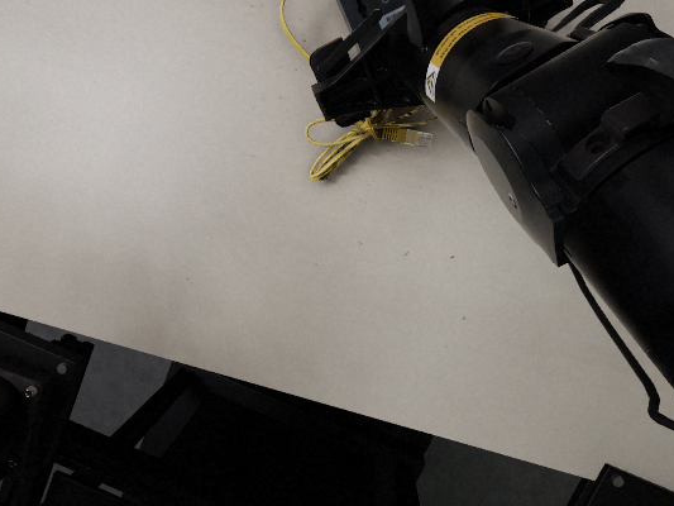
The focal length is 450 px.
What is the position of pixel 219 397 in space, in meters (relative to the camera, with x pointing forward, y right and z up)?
(0.944, -0.248, -0.304)

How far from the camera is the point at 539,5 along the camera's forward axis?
274mm

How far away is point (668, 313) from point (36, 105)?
18.26 inches

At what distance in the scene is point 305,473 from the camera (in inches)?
32.40

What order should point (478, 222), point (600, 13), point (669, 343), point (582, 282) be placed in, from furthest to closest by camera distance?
point (478, 222) → point (600, 13) → point (582, 282) → point (669, 343)

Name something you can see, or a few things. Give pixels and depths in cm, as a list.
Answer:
- yellow ethernet cable (393, 129): 36.5 cm

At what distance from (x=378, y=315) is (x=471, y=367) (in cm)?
9.3

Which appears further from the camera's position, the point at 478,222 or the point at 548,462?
the point at 548,462

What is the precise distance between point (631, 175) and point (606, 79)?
3.7 cm

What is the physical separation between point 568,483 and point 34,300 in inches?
51.52

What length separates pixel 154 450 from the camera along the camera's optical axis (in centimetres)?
98.1

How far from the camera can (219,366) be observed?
411 millimetres

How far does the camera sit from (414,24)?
0.231 metres

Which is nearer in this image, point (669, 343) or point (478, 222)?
point (669, 343)

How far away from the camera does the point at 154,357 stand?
47.73 inches

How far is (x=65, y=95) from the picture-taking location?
386mm

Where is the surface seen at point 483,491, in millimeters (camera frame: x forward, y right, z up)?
(1213, 389, -634)

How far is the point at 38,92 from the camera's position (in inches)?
15.24
